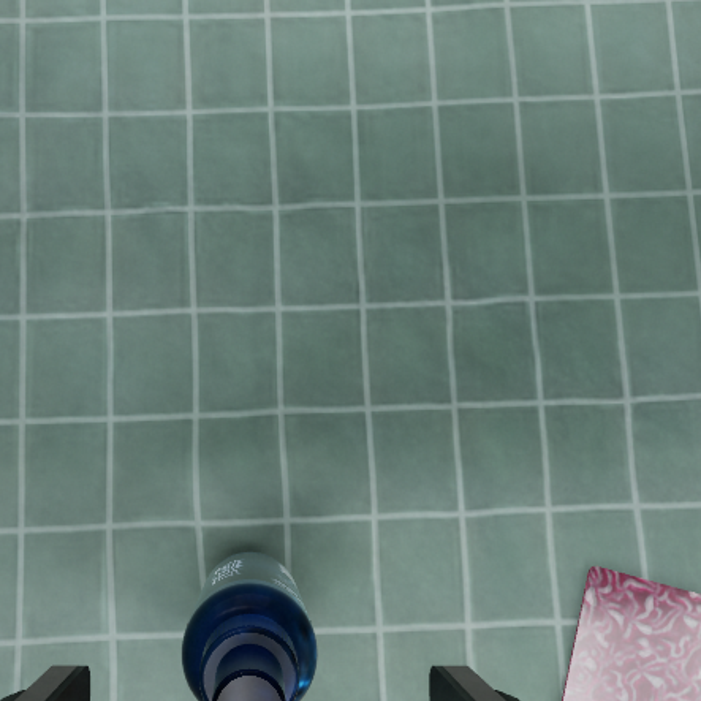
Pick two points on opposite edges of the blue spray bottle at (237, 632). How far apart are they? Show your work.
Physical size ≈ 3.8 cm
Edges: (183, 632), (314, 632)
Size in the image = 314 - 183 = 131 px
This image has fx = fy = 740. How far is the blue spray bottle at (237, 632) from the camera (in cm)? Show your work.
Depth = focal length * physical size / size in the image = 740 * 3.8 / 131 = 21.5 cm
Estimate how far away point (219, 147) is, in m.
0.339
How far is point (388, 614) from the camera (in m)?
0.315
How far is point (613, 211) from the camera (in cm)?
33.6
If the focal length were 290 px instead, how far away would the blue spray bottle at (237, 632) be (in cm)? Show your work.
Depth = focal length * physical size / size in the image = 290 * 3.8 / 131 = 8.4 cm
